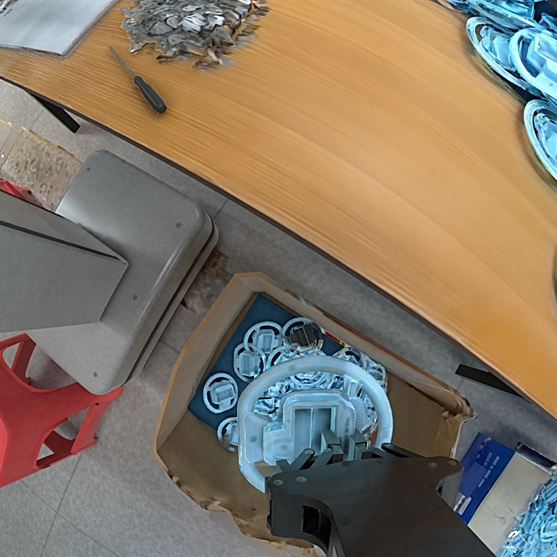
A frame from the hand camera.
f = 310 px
Q1. Forward distance along the gripper's axis, fingertips to the small screwdriver? Report lengths in m. Digits only.
A1. 0.009

Q2. Operator check: the small screwdriver left or right of TCP?
A2. left

